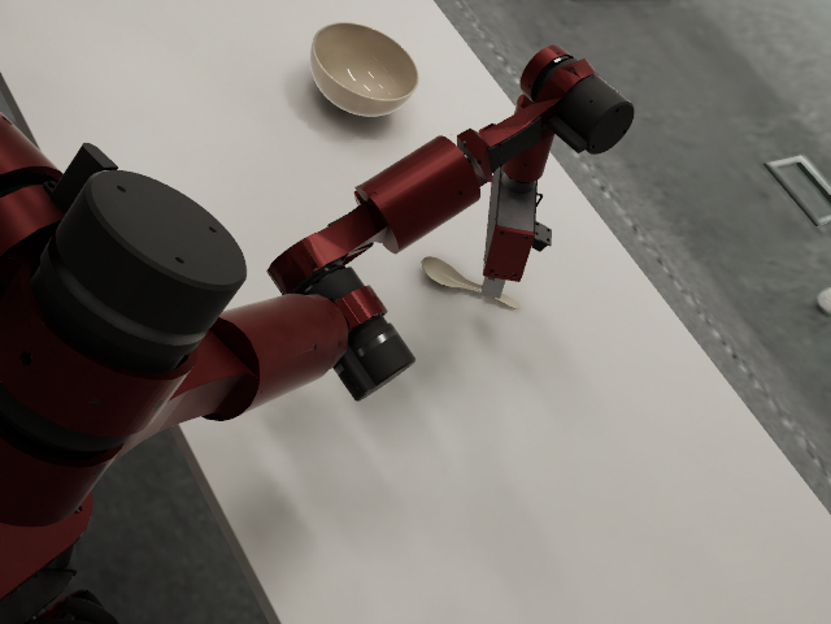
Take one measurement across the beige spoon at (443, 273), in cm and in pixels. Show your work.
True span ~ 6.9 cm
Edges: (422, 260), (468, 289)
Span in the image = sqrt((468 - 422)**2 + (289 - 260)**2) = 54 px
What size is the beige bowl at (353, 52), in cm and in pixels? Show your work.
True span ~ 15.3 cm
Edges: (311, 45), (412, 95)
Span in the image = sqrt((412 - 311)**2 + (95 - 45)**2) = 113 px
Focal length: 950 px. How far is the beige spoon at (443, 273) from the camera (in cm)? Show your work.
Depth = focal length * true span / span in the image = 950 * 6.9 / 54 = 121.4 cm
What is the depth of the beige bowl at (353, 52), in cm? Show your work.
Depth = focal length * true span / span in the image = 950 * 15.3 / 113 = 128.6 cm
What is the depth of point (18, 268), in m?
0.440
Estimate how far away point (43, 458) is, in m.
0.452
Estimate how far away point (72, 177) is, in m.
0.451
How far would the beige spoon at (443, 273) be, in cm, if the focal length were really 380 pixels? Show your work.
Depth = focal length * true span / span in the image = 380 * 6.9 / 54 = 48.6 cm
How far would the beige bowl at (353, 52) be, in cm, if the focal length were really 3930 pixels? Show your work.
Depth = focal length * true span / span in the image = 3930 * 15.3 / 113 = 532.1 cm
